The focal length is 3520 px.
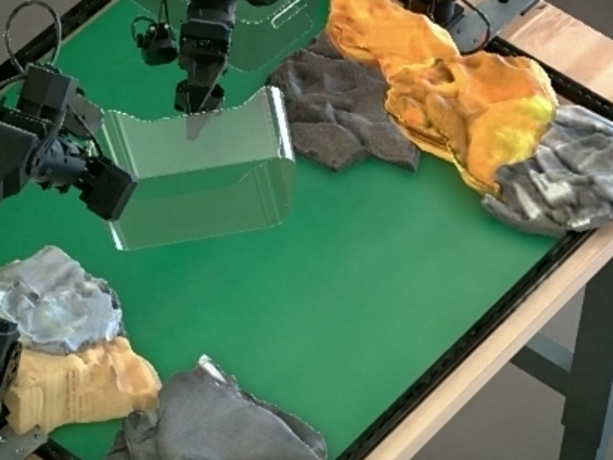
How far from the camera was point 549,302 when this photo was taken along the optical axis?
4.42 metres

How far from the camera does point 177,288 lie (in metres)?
4.40

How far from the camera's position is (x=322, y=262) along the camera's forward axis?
14.567 feet

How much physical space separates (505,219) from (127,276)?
1.614 feet

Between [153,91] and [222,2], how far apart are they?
9.53 inches

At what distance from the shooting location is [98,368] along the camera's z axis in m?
4.24

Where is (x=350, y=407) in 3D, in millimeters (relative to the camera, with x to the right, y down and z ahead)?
(53, 216, 4285)

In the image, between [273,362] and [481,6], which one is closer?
[273,362]

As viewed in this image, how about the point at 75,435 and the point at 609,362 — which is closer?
the point at 75,435

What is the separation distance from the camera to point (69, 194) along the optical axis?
4492mm

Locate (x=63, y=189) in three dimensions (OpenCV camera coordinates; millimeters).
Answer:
(-285, -47, 4114)

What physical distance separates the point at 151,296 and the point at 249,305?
0.12m

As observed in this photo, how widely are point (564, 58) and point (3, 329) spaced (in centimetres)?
99.9

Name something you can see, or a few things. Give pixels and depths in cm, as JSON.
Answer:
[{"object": "bright orange towel", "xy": [399, 36], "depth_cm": 461.0}, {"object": "blue gray towel", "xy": [45, 307], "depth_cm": 426.3}]

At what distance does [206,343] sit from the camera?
14.237 ft

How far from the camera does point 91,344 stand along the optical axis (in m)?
4.27

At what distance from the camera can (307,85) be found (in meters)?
4.60
